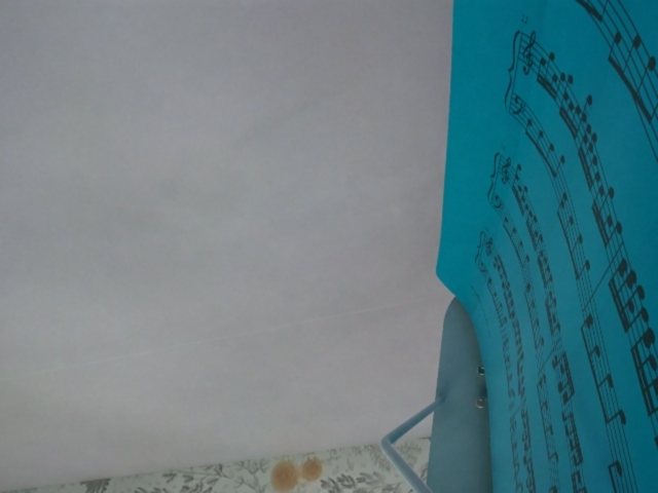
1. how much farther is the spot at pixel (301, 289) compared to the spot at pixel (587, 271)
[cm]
22.8
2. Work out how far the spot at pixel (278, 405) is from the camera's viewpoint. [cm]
48.8
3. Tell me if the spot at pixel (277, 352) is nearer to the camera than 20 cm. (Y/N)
N
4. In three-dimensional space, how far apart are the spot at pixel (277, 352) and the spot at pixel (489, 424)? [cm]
23.4
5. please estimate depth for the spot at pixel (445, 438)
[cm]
18.6
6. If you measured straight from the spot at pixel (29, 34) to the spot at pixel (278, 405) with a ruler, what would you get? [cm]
41.1
